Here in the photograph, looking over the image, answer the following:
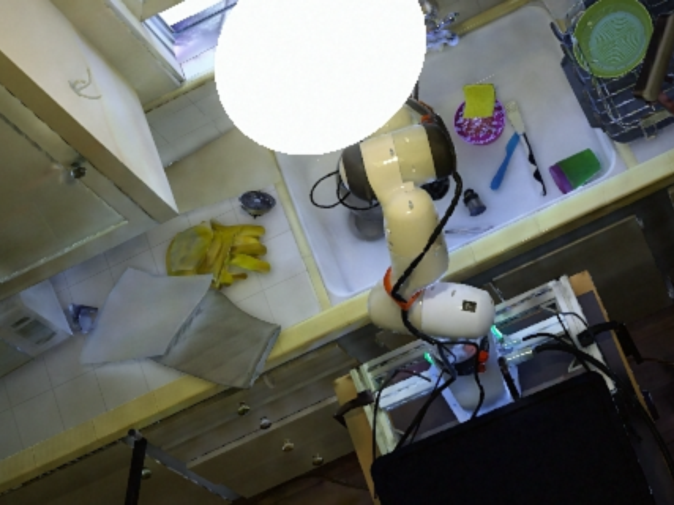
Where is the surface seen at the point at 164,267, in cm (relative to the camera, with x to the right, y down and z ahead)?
(-39.8, 3.5, 416.6)

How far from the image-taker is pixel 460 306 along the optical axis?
3445 millimetres

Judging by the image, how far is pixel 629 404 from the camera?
372.6 cm

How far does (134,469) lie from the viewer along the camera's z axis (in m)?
3.467

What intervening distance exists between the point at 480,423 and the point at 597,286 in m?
0.812

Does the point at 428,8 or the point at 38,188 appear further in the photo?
the point at 428,8

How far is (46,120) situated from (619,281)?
1626 mm

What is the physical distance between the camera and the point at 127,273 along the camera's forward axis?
13.720 feet

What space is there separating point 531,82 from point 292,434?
3.412 ft

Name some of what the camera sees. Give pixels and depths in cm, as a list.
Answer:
- grey cloth (212, 335): 404.7 cm
- white cloth (149, 310): 411.4 cm
- yellow sponge (482, 106): 418.4 cm

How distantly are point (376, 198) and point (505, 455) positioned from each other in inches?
24.56

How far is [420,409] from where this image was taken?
3.715 meters

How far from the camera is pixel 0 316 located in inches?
155.21

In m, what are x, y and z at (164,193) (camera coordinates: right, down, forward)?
(-0.359, -0.124, 3.758)

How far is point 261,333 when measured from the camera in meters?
3.999

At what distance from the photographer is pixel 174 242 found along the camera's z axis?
13.621 feet

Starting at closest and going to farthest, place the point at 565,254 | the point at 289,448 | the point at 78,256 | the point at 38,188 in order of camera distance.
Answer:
the point at 38,188 → the point at 78,256 → the point at 565,254 → the point at 289,448

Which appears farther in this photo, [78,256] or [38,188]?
[78,256]
